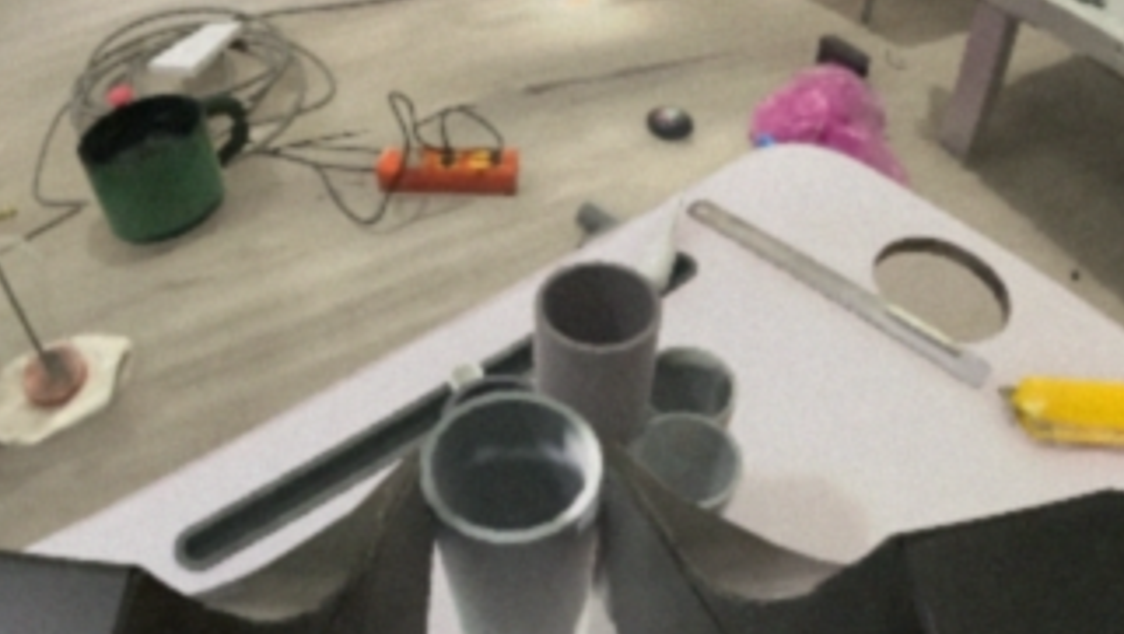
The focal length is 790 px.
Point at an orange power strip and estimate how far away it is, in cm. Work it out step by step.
Position in the image: (421, 162)
Endpoints: (375, 171), (517, 171)
Span in the image = 517 − 375 = 142 px
True span ≈ 16.0 cm
Distance from the camera = focal length × true span / span in the image = 790 × 16.0 / 142 = 89.0 cm
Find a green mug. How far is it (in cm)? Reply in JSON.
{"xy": [152, 201], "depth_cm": 79.2}
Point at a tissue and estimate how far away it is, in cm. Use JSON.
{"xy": [99, 352], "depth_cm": 71.1}
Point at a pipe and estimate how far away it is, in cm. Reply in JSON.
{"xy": [540, 548], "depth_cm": 12.5}
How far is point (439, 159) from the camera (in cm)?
89.2
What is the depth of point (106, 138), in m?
0.852
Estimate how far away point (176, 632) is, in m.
0.040
